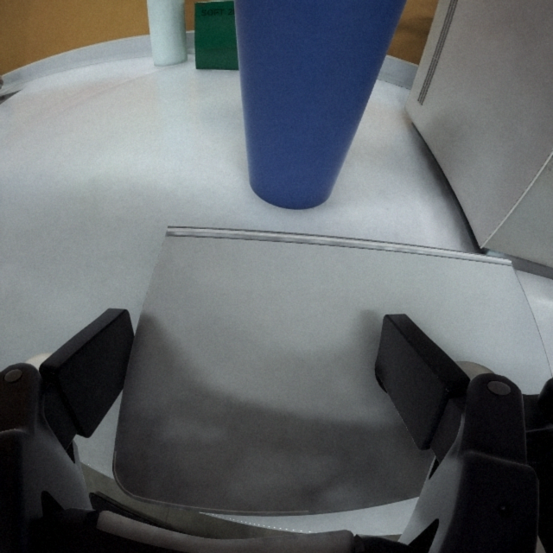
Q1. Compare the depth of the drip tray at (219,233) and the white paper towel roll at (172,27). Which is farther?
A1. the white paper towel roll

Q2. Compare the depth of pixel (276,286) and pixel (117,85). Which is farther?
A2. pixel (117,85)

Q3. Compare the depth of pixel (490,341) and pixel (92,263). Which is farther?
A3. pixel (92,263)

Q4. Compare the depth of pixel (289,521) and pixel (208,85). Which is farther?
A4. pixel (208,85)

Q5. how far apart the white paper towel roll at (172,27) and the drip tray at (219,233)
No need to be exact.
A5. 18 in

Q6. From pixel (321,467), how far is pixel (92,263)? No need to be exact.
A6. 6 in

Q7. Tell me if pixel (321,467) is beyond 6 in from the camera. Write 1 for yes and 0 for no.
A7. 0

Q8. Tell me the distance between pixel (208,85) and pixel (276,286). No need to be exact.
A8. 13 in

